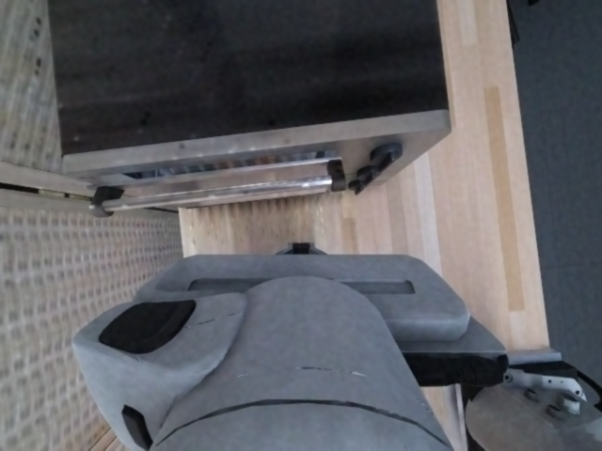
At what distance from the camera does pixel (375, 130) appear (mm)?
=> 182 millimeters
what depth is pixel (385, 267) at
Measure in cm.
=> 14 centimeters
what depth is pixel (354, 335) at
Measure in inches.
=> 2 inches
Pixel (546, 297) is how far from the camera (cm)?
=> 114 centimeters
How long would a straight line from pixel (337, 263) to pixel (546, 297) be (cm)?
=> 185 centimeters
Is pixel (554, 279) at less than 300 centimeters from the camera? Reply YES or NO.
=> YES
